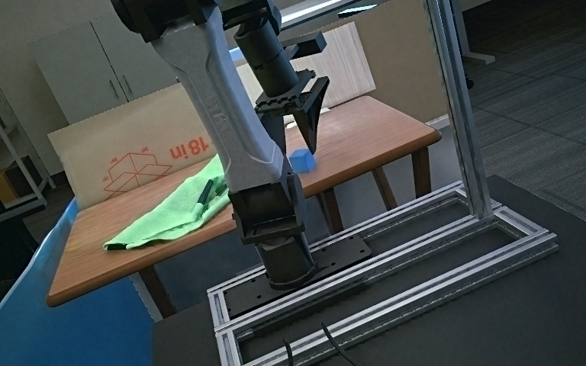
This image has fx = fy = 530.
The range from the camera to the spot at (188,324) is 679 millimetres.
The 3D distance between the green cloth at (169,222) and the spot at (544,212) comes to 543 millimetres.
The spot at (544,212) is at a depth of 641 millimetres.
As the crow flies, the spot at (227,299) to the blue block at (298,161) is 272 millimetres.
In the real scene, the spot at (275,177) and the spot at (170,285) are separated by 665 millimetres, point to point.
